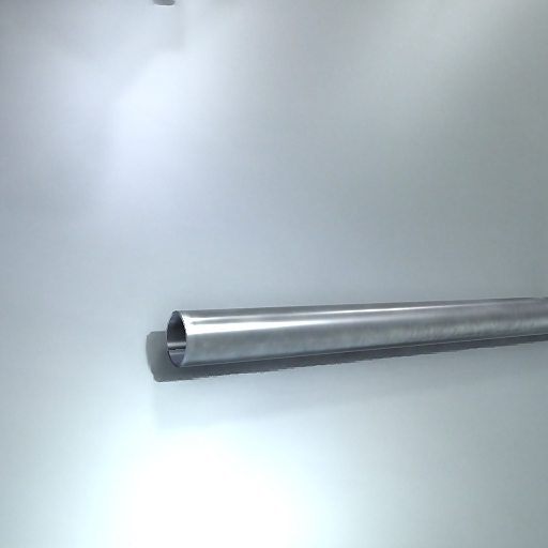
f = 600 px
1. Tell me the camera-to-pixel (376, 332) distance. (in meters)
0.250 meters
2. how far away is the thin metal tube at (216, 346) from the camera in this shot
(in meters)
0.212 meters
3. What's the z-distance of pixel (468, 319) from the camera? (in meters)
0.279 meters
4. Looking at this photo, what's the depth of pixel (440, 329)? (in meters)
0.270 meters
